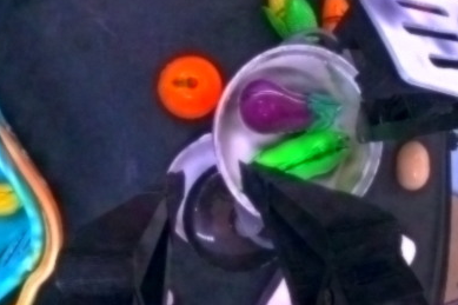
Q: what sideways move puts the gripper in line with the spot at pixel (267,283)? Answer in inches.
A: Estimate: 2.8 in right.
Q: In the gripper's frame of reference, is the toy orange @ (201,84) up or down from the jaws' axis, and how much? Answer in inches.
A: It's 0.5 in down in the gripper's frame.
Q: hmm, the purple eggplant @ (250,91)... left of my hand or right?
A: My answer: right.
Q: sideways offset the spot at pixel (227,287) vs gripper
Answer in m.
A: From here, 0.024 m right.
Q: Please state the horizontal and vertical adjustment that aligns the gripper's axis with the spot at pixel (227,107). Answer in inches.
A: It's 0.7 in right and 0.5 in down in the gripper's frame.
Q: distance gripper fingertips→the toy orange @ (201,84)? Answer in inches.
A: The gap is 6.2 in.
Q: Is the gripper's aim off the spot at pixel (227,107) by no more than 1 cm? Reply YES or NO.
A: NO
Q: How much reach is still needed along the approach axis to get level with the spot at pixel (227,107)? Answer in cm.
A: About 10.6 cm, forward only.
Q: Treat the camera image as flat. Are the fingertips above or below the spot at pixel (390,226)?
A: The fingertips appear above the spot at pixel (390,226) in the camera image.
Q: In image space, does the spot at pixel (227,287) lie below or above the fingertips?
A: In the picture, the spot at pixel (227,287) is below the fingertips.
